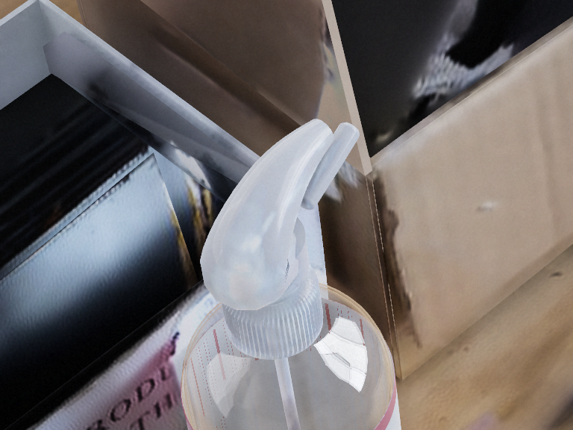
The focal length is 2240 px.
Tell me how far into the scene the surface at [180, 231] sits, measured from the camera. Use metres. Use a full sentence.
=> The distance from the camera to the surface at [180, 231] is 0.679 m.
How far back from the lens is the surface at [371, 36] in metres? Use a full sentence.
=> Relative to the camera, the surface at [371, 36] sits at a depth of 0.753 m.
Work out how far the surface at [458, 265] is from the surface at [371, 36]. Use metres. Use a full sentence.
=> The distance separating the surface at [458, 265] and the surface at [371, 36] is roughly 0.087 m.
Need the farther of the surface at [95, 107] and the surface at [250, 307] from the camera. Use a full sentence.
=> In this photo, of the surface at [95, 107] and the surface at [250, 307], the more distant one is the surface at [95, 107].
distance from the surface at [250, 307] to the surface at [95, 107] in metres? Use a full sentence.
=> The vector from the surface at [250, 307] to the surface at [95, 107] has a length of 0.180 m.
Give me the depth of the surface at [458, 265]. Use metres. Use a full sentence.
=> In camera coordinates, the surface at [458, 265] has a depth of 0.723 m.
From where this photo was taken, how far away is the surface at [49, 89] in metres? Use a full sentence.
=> From where the picture was taken, the surface at [49, 89] is about 0.748 m away.
